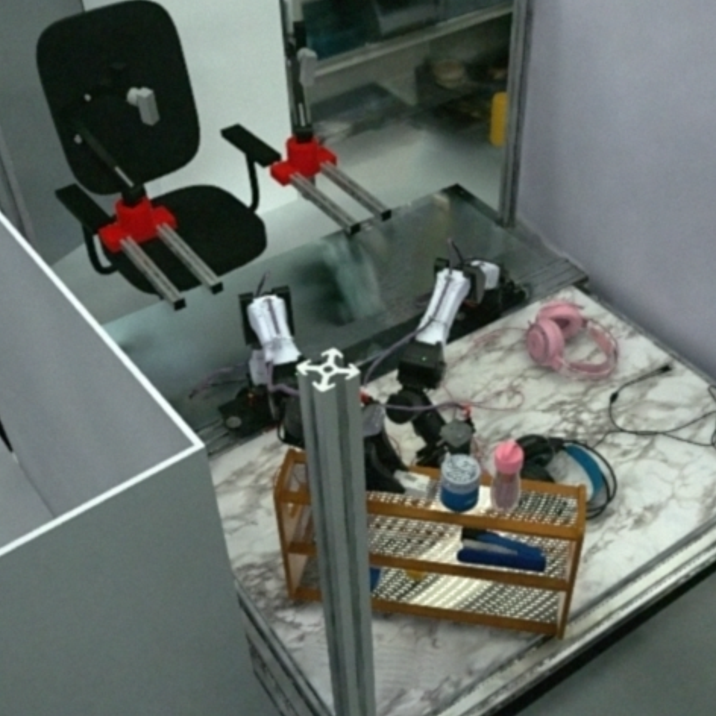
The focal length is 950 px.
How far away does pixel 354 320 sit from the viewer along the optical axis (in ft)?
7.565

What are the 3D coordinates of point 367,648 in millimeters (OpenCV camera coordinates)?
(11, 334, 1093)

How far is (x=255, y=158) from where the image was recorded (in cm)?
303.3

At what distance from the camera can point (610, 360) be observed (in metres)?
2.174

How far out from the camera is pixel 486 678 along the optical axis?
162.8cm

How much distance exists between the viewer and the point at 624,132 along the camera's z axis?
83.24 inches

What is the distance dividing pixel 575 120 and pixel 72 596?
1.808 meters

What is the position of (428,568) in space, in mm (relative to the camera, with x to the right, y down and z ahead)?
(118, 350, 1582)

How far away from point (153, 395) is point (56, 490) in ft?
3.127

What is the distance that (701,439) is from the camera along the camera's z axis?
1984mm

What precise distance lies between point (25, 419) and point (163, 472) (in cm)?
93.6

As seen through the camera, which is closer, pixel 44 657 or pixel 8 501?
pixel 44 657

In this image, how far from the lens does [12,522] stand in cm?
191.2

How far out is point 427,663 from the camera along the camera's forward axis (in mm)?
1628

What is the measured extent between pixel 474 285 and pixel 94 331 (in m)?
1.141

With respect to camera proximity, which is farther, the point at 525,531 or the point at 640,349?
the point at 640,349

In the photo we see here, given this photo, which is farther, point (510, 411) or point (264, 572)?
point (510, 411)
